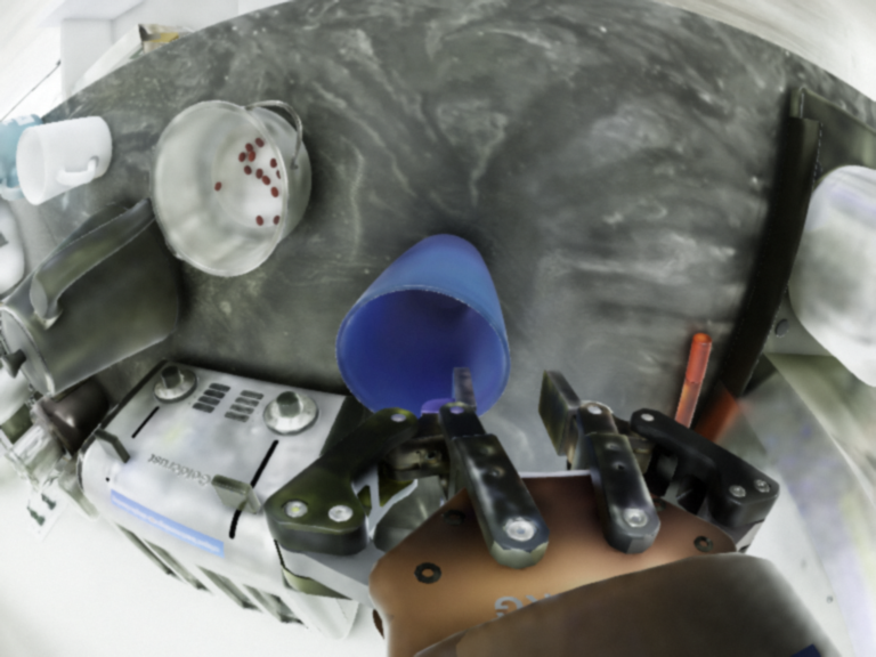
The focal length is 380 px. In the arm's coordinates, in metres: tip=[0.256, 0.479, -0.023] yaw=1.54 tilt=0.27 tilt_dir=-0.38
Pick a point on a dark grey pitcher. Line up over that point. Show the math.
Dark grey pitcher: at (70, 300)
Going straight down, the gripper lands at: (504, 359)
Offset right in the image ≈ -0.325 m
Offset up in the image ≈ 0.011 m
Image right, in the arm's axes = (cos(yaw), sin(yaw)) = (cos(1.54), sin(1.54)) = (0.031, 1.000)
Image up, in the arm's axes = (-sin(yaw), cos(yaw)) = (-1.000, 0.031)
Move = offset right × image right + offset up × image up = -0.325 × (0.031, 1.000) + 0.011 × (-1.000, 0.031) = (-0.021, -0.325) m
Target = tip + move = (0.256, 0.479) + (-0.021, -0.325) = (0.235, 0.154) m
Distance to move = √((-0.021)² + (-0.325)²) = 0.326 m
Already lined up (within 0.02 m)? 0.326 ≥ 0.02, so no
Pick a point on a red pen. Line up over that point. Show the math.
Red pen: at (690, 397)
Going straight down, the gripper lands at: (504, 359)
Offset right in the image ≈ 0.193 m
Offset up in the image ≈ -0.091 m
Image right, in the arm's axes = (cos(yaw), sin(yaw)) = (cos(1.54), sin(1.54)) = (0.031, 1.000)
Image up, in the arm's axes = (-sin(yaw), cos(yaw)) = (-1.000, 0.031)
Move = offset right × image right + offset up × image up = 0.193 × (0.031, 1.000) + (-0.091) × (-1.000, 0.031) = (0.097, 0.190) m
Target = tip + move = (0.256, 0.479) + (0.097, 0.190) = (0.353, 0.669) m
Distance to move = √(0.097² + 0.190²) = 0.213 m
Already lined up (within 0.02 m)? 0.213 ≥ 0.02, so no
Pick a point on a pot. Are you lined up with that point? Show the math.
Pot: at (232, 228)
Going straight down, the gripper lands at: (504, 359)
Offset right in the image ≈ -0.217 m
Offset up in the image ≈ 0.028 m
Image right, in the arm's axes = (cos(yaw), sin(yaw)) = (cos(1.54), sin(1.54)) = (0.031, 1.000)
Image up, in the arm's axes = (-sin(yaw), cos(yaw)) = (-1.000, 0.031)
Move = offset right × image right + offset up × image up = -0.217 × (0.031, 1.000) + 0.028 × (-1.000, 0.031) = (-0.035, -0.216) m
Target = tip + move = (0.256, 0.479) + (-0.035, -0.216) = (0.221, 0.263) m
Distance to move = √((-0.035)² + (-0.216)²) = 0.219 m
Lined up (within 0.02 m)? 0.219 ≥ 0.02, so no
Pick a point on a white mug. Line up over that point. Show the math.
White mug: at (58, 169)
Going straight down, the gripper lands at: (504, 359)
Offset right in the image ≈ -0.361 m
Offset up in the image ≈ 0.113 m
Image right, in the arm's axes = (cos(yaw), sin(yaw)) = (cos(1.54), sin(1.54)) = (0.031, 1.000)
Image up, in the arm's axes = (-sin(yaw), cos(yaw)) = (-1.000, 0.031)
Move = offset right × image right + offset up × image up = -0.361 × (0.031, 1.000) + 0.113 × (-1.000, 0.031) = (-0.124, -0.357) m
Target = tip + move = (0.256, 0.479) + (-0.124, -0.357) = (0.132, 0.122) m
Distance to move = √((-0.124)² + (-0.357)²) = 0.378 m
Already lined up (within 0.02 m)? 0.378 ≥ 0.02, so no
